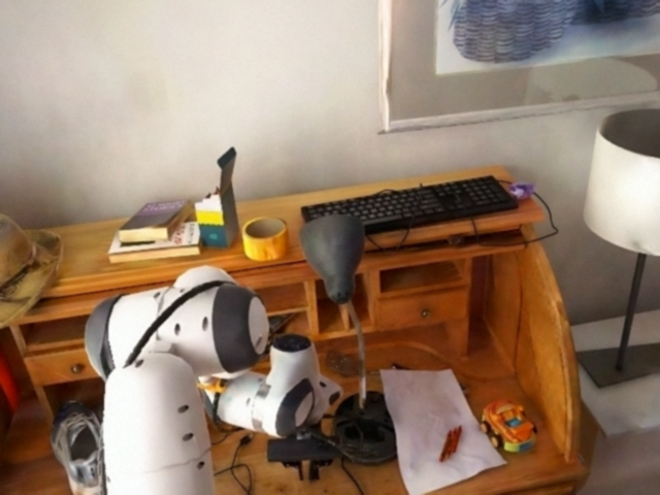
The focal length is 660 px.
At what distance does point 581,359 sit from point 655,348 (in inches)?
8.38

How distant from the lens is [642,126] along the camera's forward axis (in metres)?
1.584

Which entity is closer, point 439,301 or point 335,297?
point 335,297

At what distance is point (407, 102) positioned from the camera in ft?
4.876

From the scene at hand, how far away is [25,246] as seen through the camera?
4.203 feet

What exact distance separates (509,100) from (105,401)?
1172mm

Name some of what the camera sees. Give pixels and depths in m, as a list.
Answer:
- small drawer [45,374]: 1.409 m
- white paper sheet [417,398]: 1.453 m
- black keyboard [479,200]: 1.414 m
- orange toy car [506,430]: 1.374 m
- books [137,227]: 1.341 m
- grey desk lamp [332,260]: 1.184 m

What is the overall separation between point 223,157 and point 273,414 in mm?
492

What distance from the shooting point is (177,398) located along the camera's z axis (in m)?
0.678

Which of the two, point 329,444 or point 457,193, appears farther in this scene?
point 457,193

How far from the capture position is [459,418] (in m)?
1.467

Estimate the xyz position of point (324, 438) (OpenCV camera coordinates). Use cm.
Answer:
(-1.0, 33.5, 115.5)

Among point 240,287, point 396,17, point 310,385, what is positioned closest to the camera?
point 240,287

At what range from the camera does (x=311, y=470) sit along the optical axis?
4.474 feet

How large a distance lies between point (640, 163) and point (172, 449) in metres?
1.109

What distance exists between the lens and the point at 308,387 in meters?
1.136

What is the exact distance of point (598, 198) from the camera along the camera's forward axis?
1471mm

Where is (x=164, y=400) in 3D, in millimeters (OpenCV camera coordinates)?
(-168, 155, 669)
